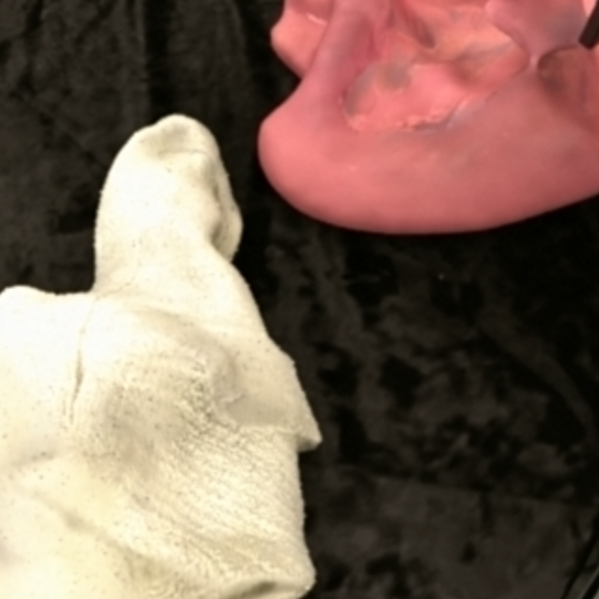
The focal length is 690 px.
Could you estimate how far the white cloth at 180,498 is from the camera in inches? roughly 8.1 inches
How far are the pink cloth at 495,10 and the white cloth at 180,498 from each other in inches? roughly 9.7 inches
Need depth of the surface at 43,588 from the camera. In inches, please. roughly 7.6 inches
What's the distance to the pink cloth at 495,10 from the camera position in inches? roughly 11.5 inches
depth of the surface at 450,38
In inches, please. roughly 13.8 inches
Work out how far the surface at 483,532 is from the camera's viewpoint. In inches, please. roughly 10.4 inches
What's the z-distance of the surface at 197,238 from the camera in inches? roughly 10.8 inches
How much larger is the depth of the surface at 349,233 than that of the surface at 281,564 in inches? roughly 4.2 inches
